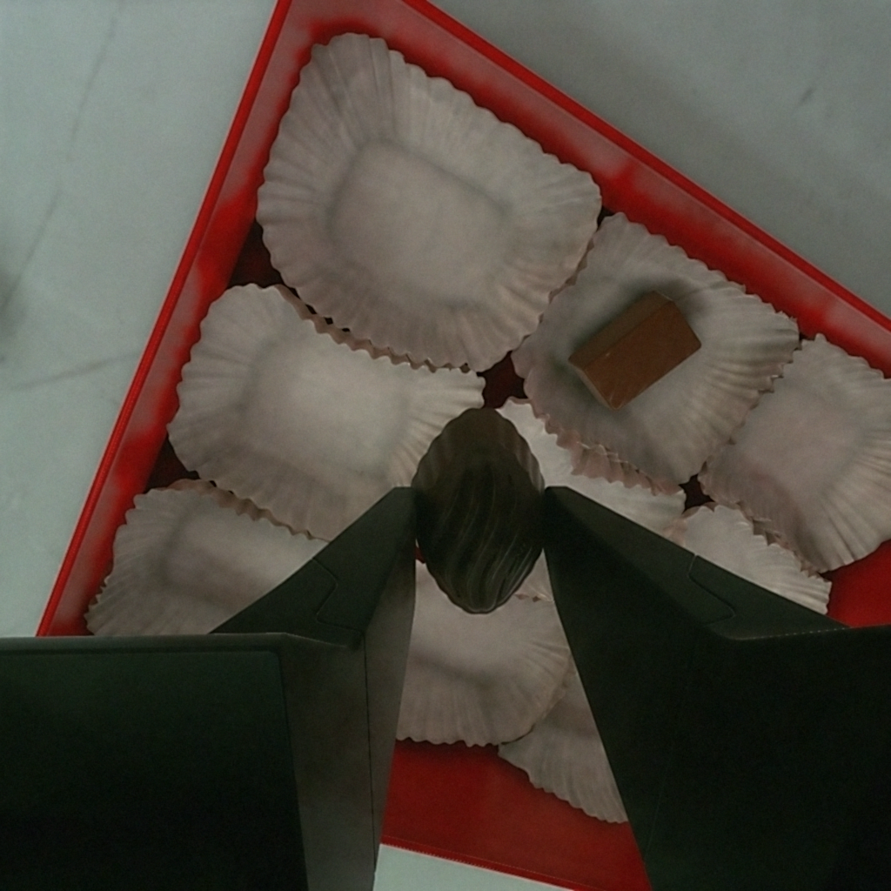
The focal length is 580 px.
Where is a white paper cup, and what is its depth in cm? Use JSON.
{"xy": [471, 260], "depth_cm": 18.1}
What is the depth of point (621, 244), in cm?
17.4
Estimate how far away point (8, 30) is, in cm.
15.0
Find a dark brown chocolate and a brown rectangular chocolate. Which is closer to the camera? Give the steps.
Dark brown chocolate: pixel (485, 510), depth ≈ 9.6 cm
Brown rectangular chocolate: pixel (648, 336), depth ≈ 17.6 cm
Comparison: 9.6 < 17.6
Answer: dark brown chocolate
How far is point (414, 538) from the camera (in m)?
0.092
